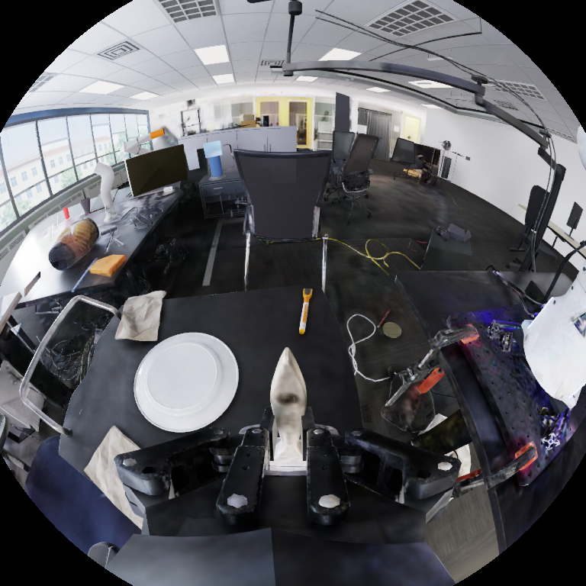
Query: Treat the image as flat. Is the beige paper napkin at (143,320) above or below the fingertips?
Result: Above
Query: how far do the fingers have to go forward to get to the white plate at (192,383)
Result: 17.5 cm
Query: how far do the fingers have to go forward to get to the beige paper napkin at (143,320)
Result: 26.4 cm
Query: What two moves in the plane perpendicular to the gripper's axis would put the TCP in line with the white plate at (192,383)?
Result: Left by 15.1 cm, then down by 2.6 cm
